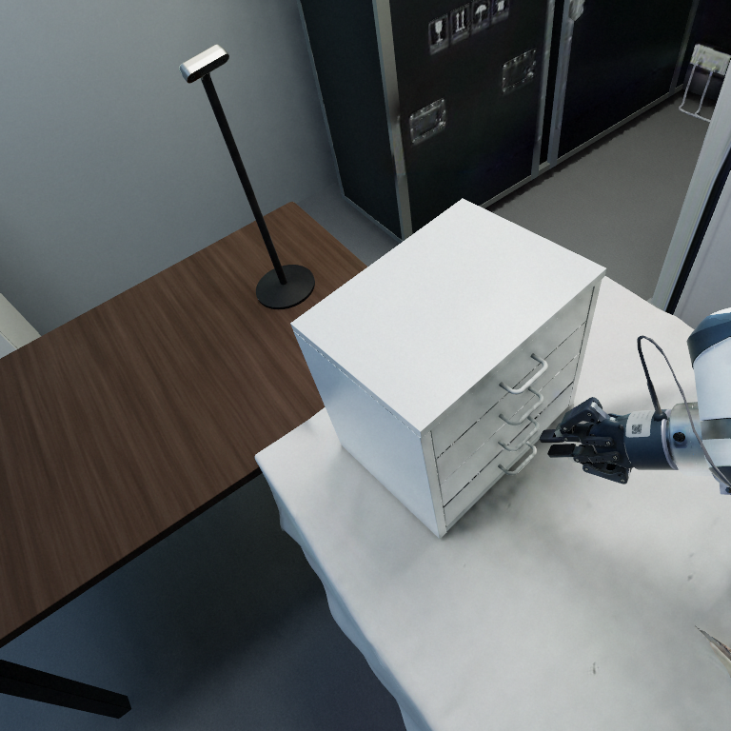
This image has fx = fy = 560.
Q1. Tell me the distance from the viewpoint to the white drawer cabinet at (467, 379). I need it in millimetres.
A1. Around 678 mm

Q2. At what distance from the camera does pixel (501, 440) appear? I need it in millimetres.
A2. Around 858 mm

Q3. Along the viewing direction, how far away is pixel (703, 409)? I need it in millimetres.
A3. Around 559 mm

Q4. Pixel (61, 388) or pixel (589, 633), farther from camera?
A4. Pixel (61, 388)

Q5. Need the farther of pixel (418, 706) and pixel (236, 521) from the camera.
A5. Pixel (236, 521)

